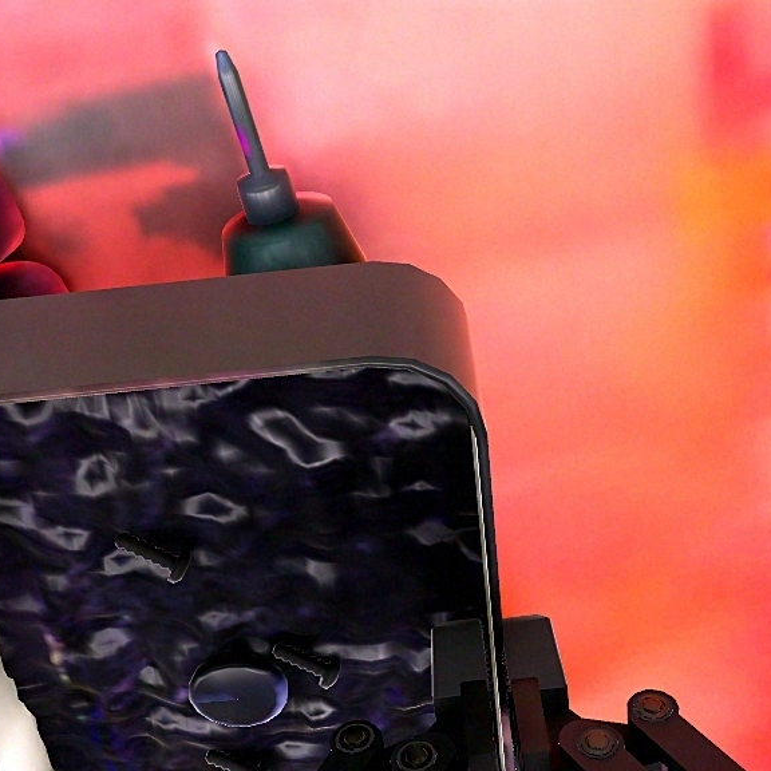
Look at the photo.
What's the spacing between the jaw tips and the electric screwdriver? Tell me briefly.
Answer:
Around 9.8 cm to the electric screwdriver.
